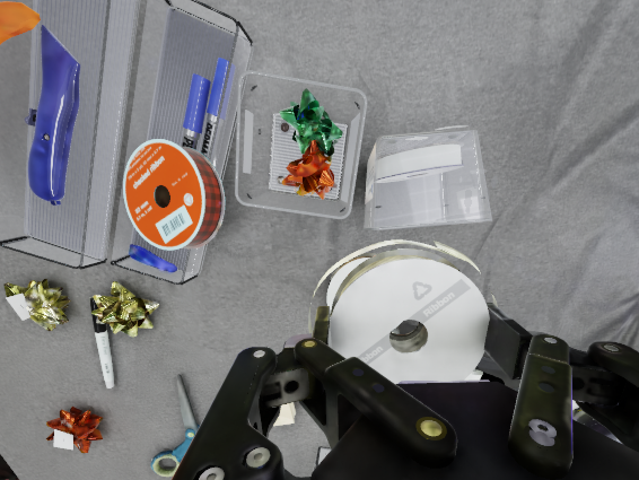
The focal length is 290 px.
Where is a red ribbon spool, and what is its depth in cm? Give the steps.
Position in the image: (167, 183)
Endpoints: (173, 142), (173, 249)
Size in the image = 249 - 142 = 107 px
Real size ~ 9.5 cm
Depth = focal length * real size / size in the image = 290 * 9.5 / 107 = 25.7 cm
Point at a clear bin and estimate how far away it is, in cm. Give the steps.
Position in the image: (400, 168)
Endpoints: (365, 184), (486, 172)
Size in the image = sqrt((486 - 365)**2 + (184 - 172)**2) = 122 px
Real size ~ 10.2 cm
Depth = focal length * real size / size in the image = 290 * 10.2 / 122 = 24.2 cm
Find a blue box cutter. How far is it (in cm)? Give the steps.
Position in the image: (54, 148)
Endpoints: (37, 196), (63, 44)
Size in the image = sqrt((63 - 37)**2 + (196 - 44)**2) = 154 px
Real size ~ 12.8 cm
Depth = focal length * real size / size in the image = 290 * 12.8 / 154 = 24.1 cm
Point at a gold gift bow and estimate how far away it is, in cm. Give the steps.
Position in the image: (134, 315)
Endpoints: (112, 330), (132, 293)
Size in the image = sqrt((132 - 112)**2 + (330 - 293)**2) = 42 px
Real size ~ 4.9 cm
Depth = focal length * real size / size in the image = 290 * 4.9 / 42 = 33.8 cm
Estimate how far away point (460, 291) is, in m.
0.140
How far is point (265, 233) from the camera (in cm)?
33.4
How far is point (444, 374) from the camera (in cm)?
15.5
